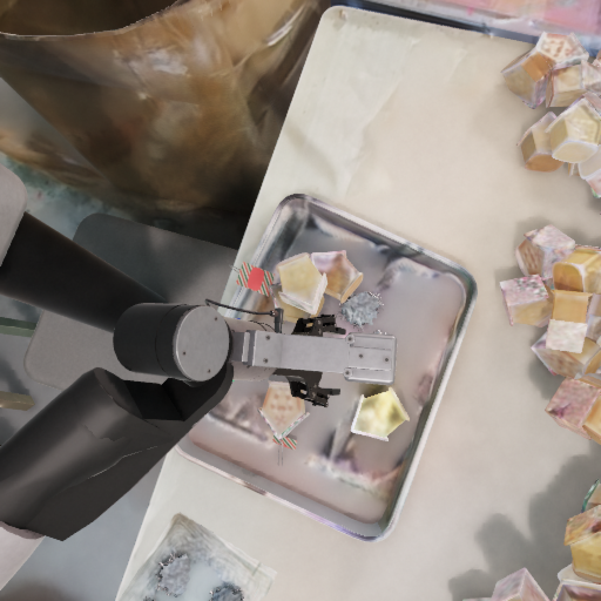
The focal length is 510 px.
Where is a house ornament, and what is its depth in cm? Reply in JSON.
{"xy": [292, 409], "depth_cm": 72.3}
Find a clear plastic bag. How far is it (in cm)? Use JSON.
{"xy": [200, 545], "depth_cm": 73.6}
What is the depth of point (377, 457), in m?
0.74
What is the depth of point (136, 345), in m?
0.39
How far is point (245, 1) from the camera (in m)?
0.79
